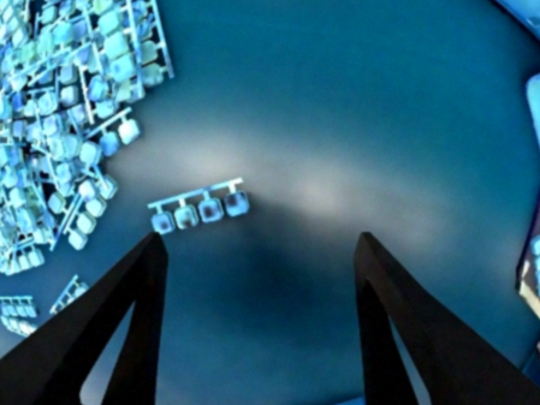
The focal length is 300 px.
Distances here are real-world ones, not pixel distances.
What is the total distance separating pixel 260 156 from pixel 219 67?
0.048 meters

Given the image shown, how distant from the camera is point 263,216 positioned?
14.6 centimetres

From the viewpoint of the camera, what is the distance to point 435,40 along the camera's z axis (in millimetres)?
124

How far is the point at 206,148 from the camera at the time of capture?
14.0 centimetres

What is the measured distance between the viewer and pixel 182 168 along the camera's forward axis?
0.466 feet

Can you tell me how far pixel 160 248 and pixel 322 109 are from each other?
9.4 cm

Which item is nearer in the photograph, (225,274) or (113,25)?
(113,25)

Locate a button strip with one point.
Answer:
(190, 219)

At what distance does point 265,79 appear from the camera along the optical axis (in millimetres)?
133

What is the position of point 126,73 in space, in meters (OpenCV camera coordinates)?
(-0.062, -0.056, 0.112)

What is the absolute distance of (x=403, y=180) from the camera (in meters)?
0.140

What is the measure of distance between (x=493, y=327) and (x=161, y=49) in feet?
0.891

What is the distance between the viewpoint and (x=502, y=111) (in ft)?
0.424

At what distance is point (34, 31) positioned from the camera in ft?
0.414

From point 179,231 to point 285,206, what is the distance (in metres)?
0.056

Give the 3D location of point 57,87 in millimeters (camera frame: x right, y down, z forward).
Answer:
(-122, -67, 133)

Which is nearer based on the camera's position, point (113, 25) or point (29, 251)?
point (113, 25)
